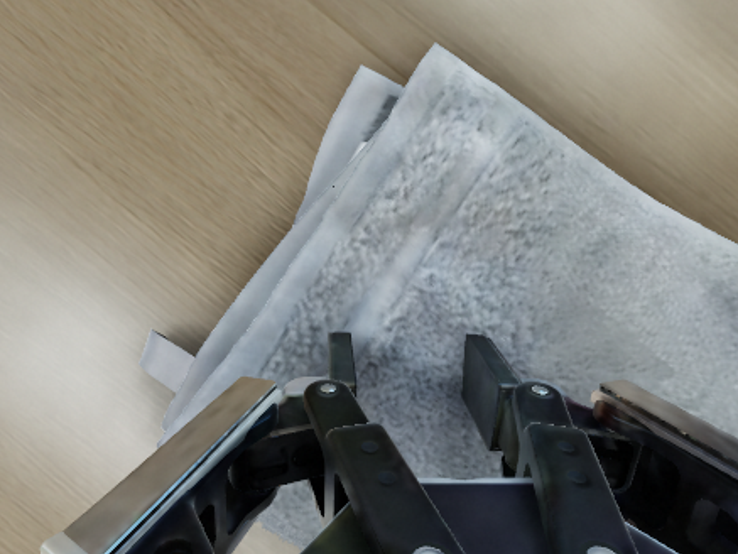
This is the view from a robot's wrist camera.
Which object has the greater depth, the spot at pixel x=463, y=536 or the spot at pixel x=586, y=9?
spot at pixel x=586, y=9
Is it the case that the spot at pixel x=581, y=472 lies farther from the camera than the spot at pixel x=44, y=463? Write 1 for yes and 0 for no.
0
Who is nearer to the camera, the spot at pixel x=578, y=311 or the spot at pixel x=412, y=61?
spot at pixel x=578, y=311
please estimate depth for the spot at pixel x=103, y=301
I need it in inches. Leave out the unit.
6.9
